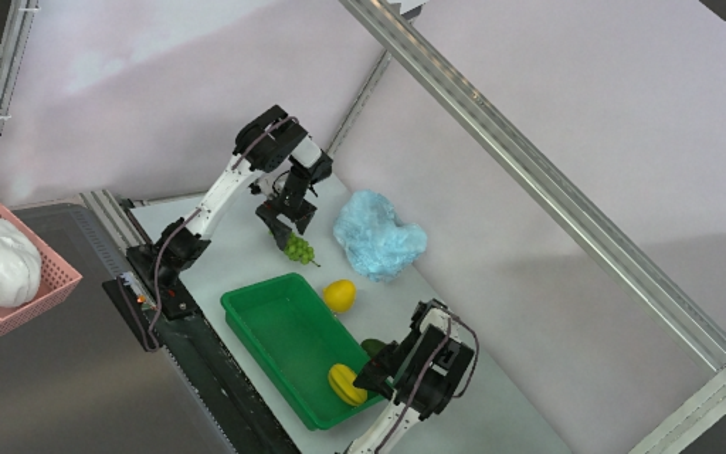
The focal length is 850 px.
**Estimate, in the real 3D scene, the distance from the green grapes near (299,250) to the green tray near (308,345). Roughly is fine. Spell it out.**
Twenty-six centimetres

**Tell me the distance from the viewpoint to the spot at pixel (369,278). Roughly is fine. Spell it out.**
Two hundred twenty-seven centimetres

**Give me the range from the camera to the green grapes near (299,250). Roughly is fine. Spell it out.**
Two hundred twelve centimetres

**How far is the smooth yellow fruit near (342,288) located from the blue plastic bag near (362,224)? Roughly is fine. Spell it out.**
Twenty-nine centimetres

**What's the distance from my viewpoint to the spot at pixel (424,46)? Roughly is fine. Spell it out.**
Ninety-five centimetres

